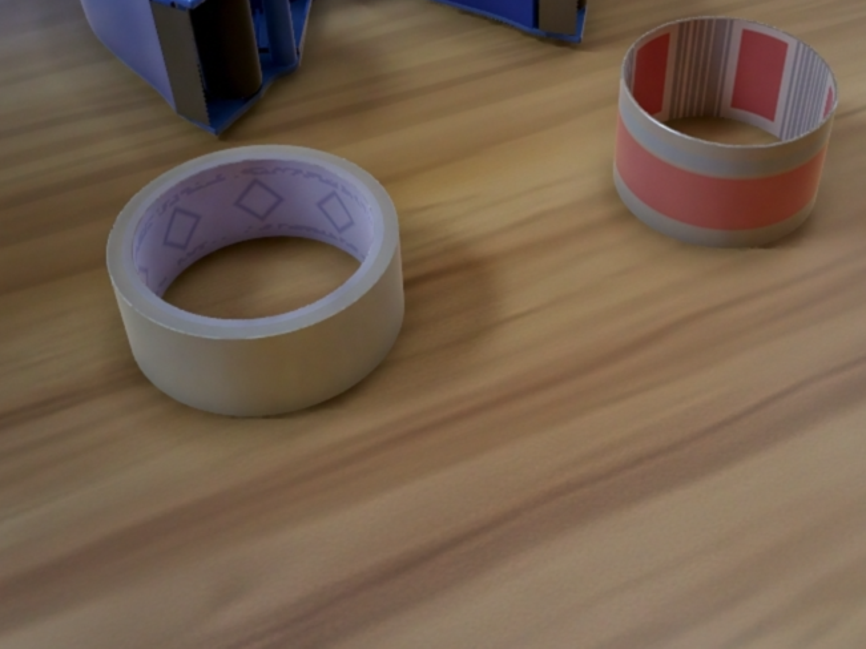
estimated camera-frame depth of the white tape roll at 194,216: 17 inches
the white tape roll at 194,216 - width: 3 inches
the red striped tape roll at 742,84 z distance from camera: 20 inches
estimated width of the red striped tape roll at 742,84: 3 inches
